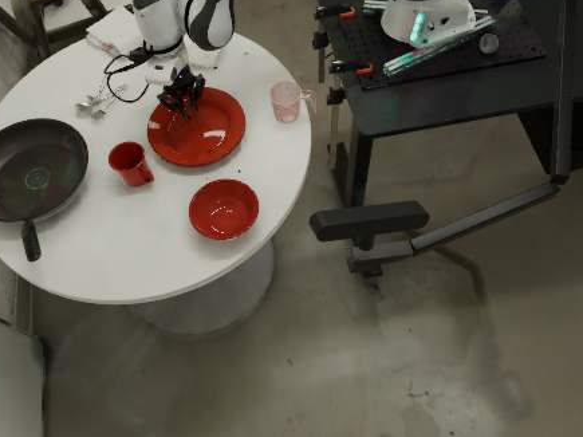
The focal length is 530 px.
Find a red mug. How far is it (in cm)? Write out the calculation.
Location: (134, 161)
Edge pixels: (122, 143), (137, 187)
Size in the image = sqrt((137 - 122)^2 + (187 - 143)^2) = 46 px
Physical size: about 11.4 cm
Depth = focal length * physical size / size in the image = 530 * 11.4 / 46 = 131.3 cm
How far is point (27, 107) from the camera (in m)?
1.501
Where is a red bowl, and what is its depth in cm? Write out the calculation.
Location: (237, 215)
Edge pixels: (189, 209), (258, 209)
Size in the image = 258 - 189 = 69 px
Physical size: about 16.3 cm
Depth = focal length * physical size / size in the image = 530 * 16.3 / 69 = 125.2 cm
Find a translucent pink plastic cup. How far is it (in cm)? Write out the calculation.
Location: (292, 94)
Edge pixels: (272, 108), (310, 90)
Size in the image = sqrt((310 - 272)^2 + (108 - 90)^2) = 42 px
Physical size: about 10.7 cm
Depth = focal length * physical size / size in the image = 530 * 10.7 / 42 = 135.0 cm
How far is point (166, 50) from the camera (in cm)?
118.6
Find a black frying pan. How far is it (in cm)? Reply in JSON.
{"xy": [24, 180], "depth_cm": 138.7}
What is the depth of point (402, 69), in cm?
128.4
